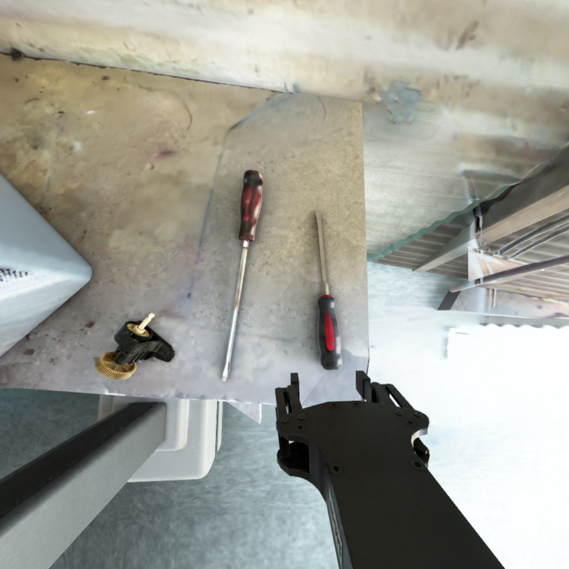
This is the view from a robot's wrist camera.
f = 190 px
What distance separates the black gearbox at column 130, row 349 from the camera?
A. 23.7 cm
B. 10.8 cm
=> A.
I'd like the distance from the camera to the long screwdriver at column 251, row 181.
A. 28.9 cm
B. 17.2 cm
=> A.
Give the depth of the surface at column 97, row 467 relative to the camera.
A. 50.8 cm
B. 24.2 cm
=> A.
distance camera the surface at column 310, row 471
A. 5.1 cm
B. 19.0 cm
C. 9.9 cm
D. 2.7 cm
=> C.
Give me the depth of the surface at column 272, row 374.
A. 28.2 cm
B. 12.0 cm
C. 18.4 cm
=> A.
What's the camera's distance to the surface at column 419, row 525?
A. 4.3 cm
B. 8.8 cm
C. 6.1 cm
D. 12.5 cm
=> C.
